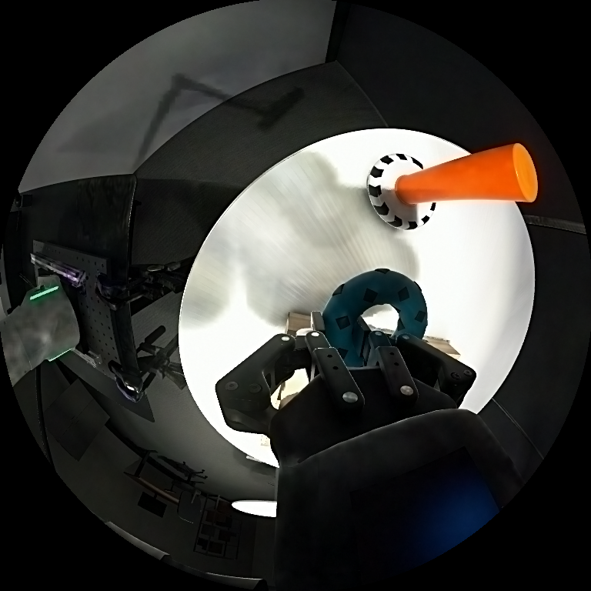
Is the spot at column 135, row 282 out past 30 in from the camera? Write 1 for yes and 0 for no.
0
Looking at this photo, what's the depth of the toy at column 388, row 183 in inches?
~8.1 in
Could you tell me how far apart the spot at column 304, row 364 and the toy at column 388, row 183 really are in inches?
~8.8 in
